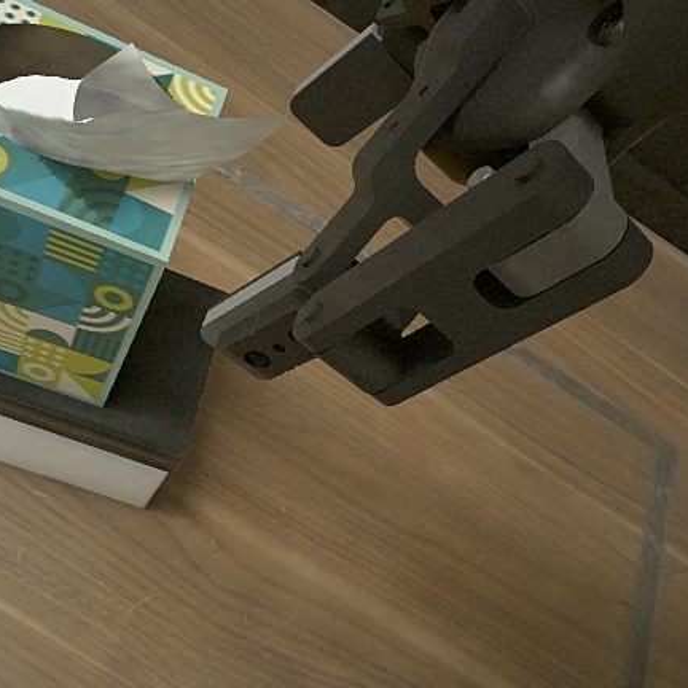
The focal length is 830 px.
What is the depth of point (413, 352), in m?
0.157
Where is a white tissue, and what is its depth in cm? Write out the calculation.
Position in the image: (150, 144)
Edges: (99, 170), (146, 66)
Apparent size = sqrt((146 - 99)**2 + (170 - 66)**2) = 114 px
Actual size ~ 4.4 cm
Distance from the camera = focal length * actual size / apparent size = 830 * 4.4 / 114 = 32.0 cm
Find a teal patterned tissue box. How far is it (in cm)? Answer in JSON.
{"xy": [82, 247], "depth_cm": 32.0}
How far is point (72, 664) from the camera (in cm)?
43.3
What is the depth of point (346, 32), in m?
0.809
